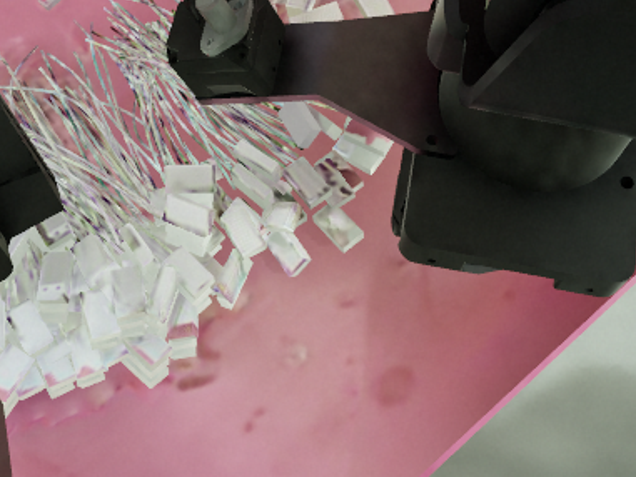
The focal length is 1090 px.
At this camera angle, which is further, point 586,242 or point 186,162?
point 186,162

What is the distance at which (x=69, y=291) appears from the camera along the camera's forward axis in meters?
0.437

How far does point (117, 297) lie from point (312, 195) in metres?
0.090

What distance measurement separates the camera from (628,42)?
0.218m

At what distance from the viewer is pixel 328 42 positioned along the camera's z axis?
1.029 ft

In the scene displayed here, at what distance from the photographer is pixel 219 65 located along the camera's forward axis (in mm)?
301

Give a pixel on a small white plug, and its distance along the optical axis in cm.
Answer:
(194, 182), 45.1 cm

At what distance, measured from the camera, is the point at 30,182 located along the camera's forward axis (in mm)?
360

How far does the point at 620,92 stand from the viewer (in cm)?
23.5

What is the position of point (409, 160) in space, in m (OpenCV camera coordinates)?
(0.028, -0.023, 0.329)

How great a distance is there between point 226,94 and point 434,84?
6.1 cm

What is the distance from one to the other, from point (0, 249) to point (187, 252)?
11.1 cm

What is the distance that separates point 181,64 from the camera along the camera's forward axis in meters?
0.305

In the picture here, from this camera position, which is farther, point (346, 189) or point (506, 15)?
point (346, 189)

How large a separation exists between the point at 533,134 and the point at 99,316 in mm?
222

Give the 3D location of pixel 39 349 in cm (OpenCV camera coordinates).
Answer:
(-11.1, 4.4, 43.9)

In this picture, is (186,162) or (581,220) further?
(186,162)

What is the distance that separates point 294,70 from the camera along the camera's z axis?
0.313m
